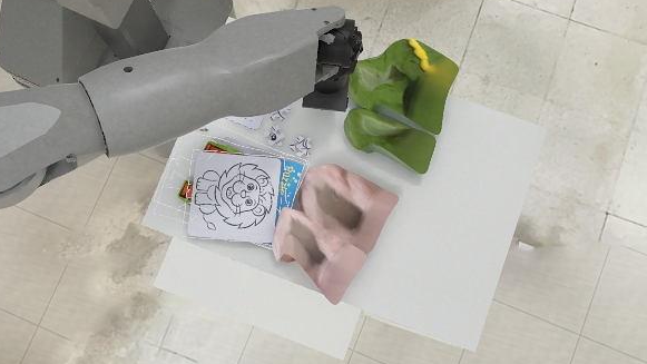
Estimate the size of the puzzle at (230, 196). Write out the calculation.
Real size ≈ 15.2 cm
Endpoints: (186, 192), (281, 201)
Apparent size = √((281 − 186)² + (201 − 192)²) = 95 px
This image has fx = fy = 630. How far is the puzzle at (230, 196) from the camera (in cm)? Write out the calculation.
Depth = focal length × real size ÷ apparent size = 630 × 15.2 ÷ 95 = 100.8 cm
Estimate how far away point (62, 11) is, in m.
1.594
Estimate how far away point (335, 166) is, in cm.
96.6
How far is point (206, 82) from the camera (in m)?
0.712
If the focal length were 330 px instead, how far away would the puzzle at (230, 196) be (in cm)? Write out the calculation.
Depth = focal length × real size ÷ apparent size = 330 × 15.2 ÷ 95 = 52.8 cm
